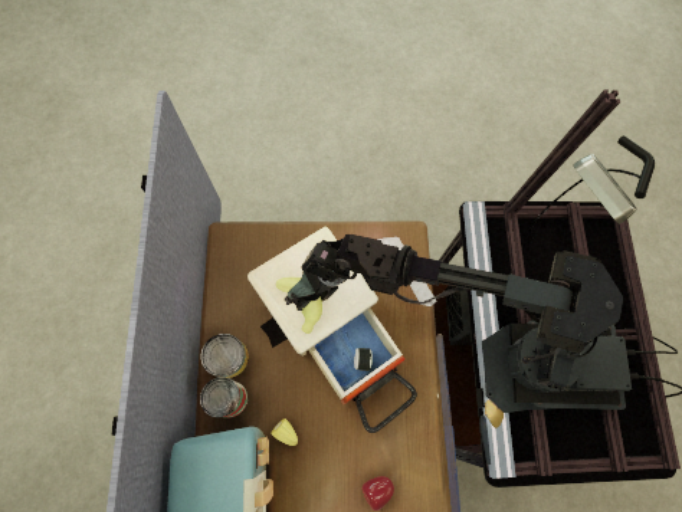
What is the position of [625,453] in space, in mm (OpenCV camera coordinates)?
(503, 348, 855)

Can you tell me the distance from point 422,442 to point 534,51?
164.7 cm

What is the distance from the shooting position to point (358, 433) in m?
0.819

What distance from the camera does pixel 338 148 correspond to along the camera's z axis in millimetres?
1720

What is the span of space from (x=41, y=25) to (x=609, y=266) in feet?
6.597

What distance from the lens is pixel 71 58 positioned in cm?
179.9

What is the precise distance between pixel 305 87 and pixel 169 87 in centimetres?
47.4

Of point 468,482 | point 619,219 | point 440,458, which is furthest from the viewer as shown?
point 468,482

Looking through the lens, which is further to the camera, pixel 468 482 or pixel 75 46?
pixel 75 46

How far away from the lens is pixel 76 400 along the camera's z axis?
1.461m

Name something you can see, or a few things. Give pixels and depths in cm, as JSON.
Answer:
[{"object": "tin can", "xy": [235, 354], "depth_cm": 80.5}, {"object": "teal toy microwave", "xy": [202, 496], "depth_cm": 65.2}, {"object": "drawer", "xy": [376, 380], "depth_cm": 76.1}]

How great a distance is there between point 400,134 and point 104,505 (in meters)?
1.418

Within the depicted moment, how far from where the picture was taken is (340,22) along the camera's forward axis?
188.3 centimetres

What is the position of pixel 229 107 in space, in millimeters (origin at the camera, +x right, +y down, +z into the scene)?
(-383, -522, 1757)

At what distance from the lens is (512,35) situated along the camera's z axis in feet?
6.201

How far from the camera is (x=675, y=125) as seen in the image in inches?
70.33

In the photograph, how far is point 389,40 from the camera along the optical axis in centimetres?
186.3

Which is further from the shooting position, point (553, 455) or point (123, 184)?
point (123, 184)
